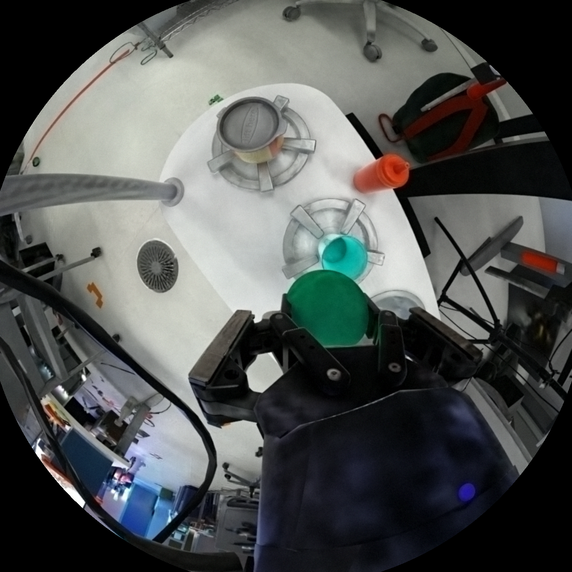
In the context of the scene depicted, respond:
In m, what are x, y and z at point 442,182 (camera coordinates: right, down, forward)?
(0.347, -0.230, 0.329)

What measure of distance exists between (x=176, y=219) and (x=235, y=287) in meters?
0.14

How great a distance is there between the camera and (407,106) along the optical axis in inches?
15.76

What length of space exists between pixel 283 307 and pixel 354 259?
0.13 meters

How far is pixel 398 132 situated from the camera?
53.3 cm

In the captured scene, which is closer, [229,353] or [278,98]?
[229,353]

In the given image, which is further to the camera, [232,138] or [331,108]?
[331,108]

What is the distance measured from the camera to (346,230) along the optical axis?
24.5 centimetres

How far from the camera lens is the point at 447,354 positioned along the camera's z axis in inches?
3.00

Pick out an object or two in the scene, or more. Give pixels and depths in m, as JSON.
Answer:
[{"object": "red ketchup bottle", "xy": [368, 179], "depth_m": 0.193}]

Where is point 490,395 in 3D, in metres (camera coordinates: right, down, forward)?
(0.366, 0.196, 0.203)

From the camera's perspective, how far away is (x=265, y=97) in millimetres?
204

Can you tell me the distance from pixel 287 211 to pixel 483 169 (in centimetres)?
35.3

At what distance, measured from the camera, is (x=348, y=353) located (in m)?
0.09

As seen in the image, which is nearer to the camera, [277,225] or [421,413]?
[421,413]

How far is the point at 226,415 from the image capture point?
73 mm

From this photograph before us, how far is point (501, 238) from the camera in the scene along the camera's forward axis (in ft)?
2.00

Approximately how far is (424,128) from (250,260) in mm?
648
